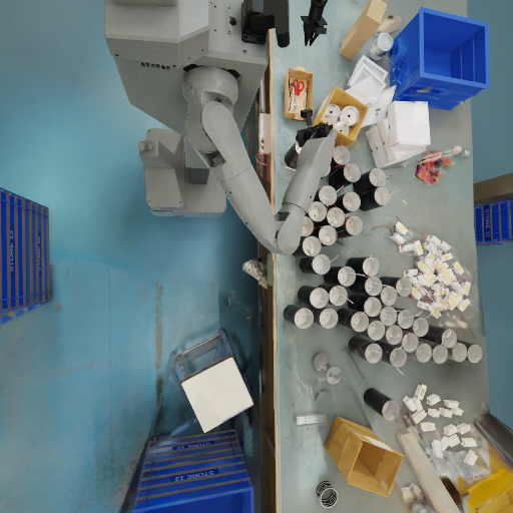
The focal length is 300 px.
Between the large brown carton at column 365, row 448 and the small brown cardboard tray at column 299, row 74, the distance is 1.93 m.
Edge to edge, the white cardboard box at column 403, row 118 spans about 0.20 m.
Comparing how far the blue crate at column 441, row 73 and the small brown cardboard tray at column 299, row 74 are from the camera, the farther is the blue crate.
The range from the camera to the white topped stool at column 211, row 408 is 1.61 m.
